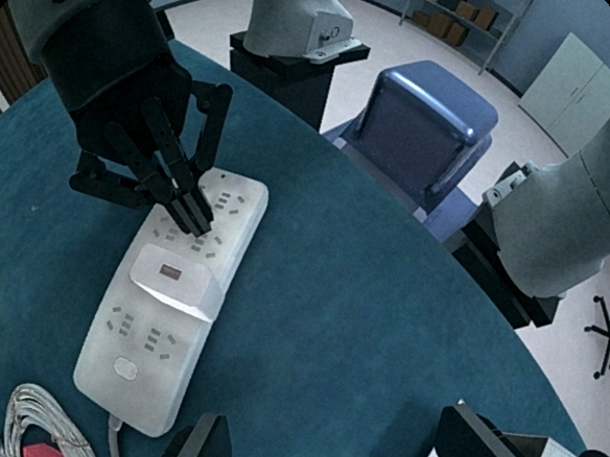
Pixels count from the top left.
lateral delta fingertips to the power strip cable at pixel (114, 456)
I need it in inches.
left by 6.6 inches
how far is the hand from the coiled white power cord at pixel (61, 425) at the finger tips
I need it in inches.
10.0 inches
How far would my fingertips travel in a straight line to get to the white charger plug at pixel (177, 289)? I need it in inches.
4.4 inches
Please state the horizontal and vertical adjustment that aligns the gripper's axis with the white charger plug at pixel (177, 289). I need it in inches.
left by 3.3 inches / up by 1.5 inches
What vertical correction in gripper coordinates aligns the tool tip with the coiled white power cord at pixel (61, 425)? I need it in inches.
down by 3.6 inches
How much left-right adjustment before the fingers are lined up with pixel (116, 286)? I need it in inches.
left by 6.4 inches
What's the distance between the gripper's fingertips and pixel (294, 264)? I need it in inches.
6.9 inches
